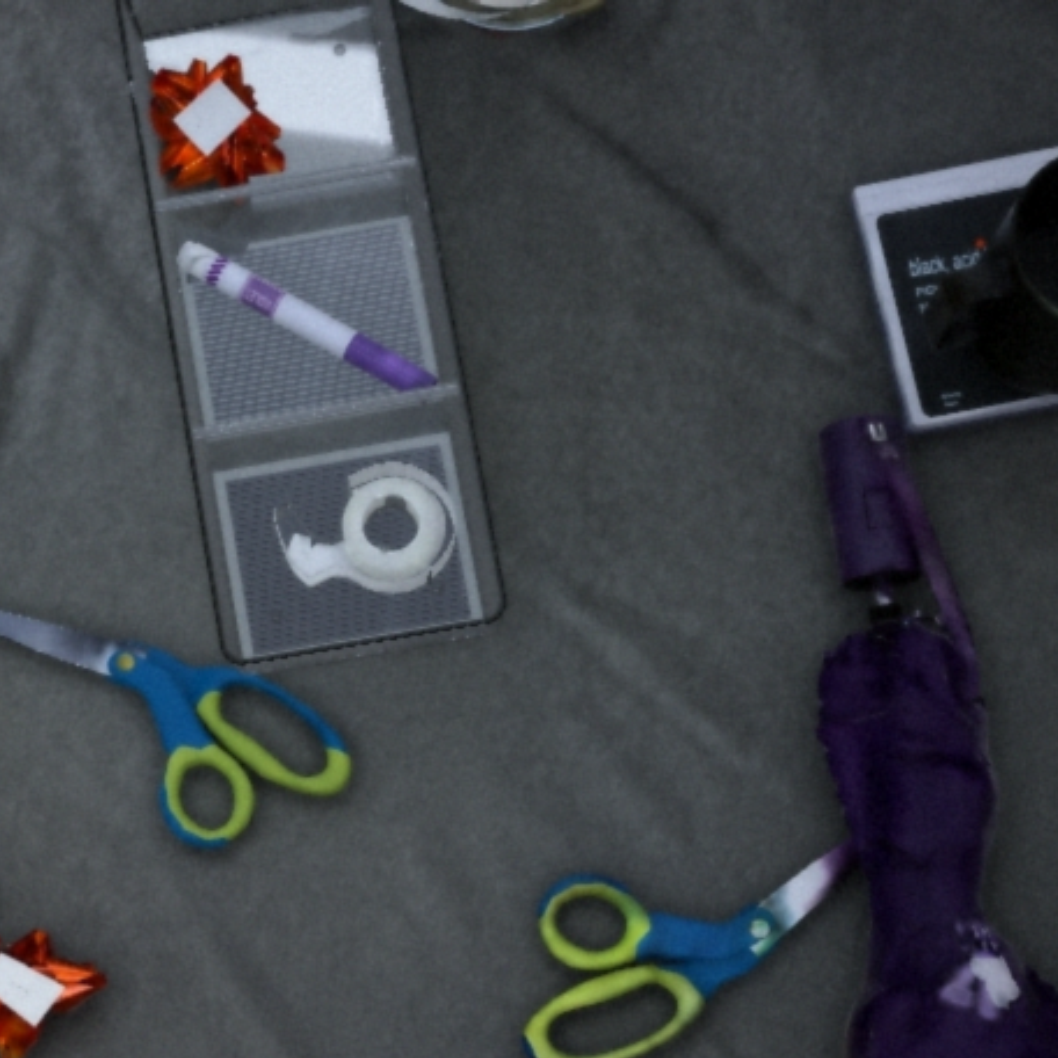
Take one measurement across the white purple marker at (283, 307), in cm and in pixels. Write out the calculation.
Physical size ≈ 9.2 cm
Edge pixels: (181, 250), (347, 344)
Size in pixels = √((347 − 181)² + (344 − 250)²) = 191 px
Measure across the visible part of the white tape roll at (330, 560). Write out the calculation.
Physical size ≈ 8.2 cm
Edge pixels: (285, 558), (454, 510)
Size in pixels = √((454 − 285)² + (558 − 510)²) = 176 px
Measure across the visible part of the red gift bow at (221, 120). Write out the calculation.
Physical size ≈ 5.3 cm
Edge pixels: (155, 132), (264, 114)
Size in pixels = √((264 − 155)² + (132 − 114)²) = 110 px
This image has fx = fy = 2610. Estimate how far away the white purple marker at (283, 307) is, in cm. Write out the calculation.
Depth = focal length × physical size / size in pixels = 2610 × 9.2 / 191 = 125.7 cm
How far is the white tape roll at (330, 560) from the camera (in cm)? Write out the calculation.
Depth = focal length × physical size / size in pixels = 2610 × 8.2 / 176 = 121.6 cm
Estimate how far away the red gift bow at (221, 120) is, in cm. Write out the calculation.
Depth = focal length × physical size / size in pixels = 2610 × 5.3 / 110 = 125.8 cm
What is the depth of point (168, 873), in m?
1.199
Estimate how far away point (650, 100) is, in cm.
125.0
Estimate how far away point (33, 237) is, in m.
1.261
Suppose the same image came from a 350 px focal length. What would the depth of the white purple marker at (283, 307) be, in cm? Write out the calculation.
Depth = focal length × physical size / size in pixels = 350 × 9.2 / 191 = 16.9 cm
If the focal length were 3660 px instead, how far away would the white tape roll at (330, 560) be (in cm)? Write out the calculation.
Depth = focal length × physical size / size in pixels = 3660 × 8.2 / 176 = 170.5 cm
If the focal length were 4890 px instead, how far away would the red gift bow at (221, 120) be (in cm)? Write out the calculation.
Depth = focal length × physical size / size in pixels = 4890 × 5.3 / 110 = 235.6 cm
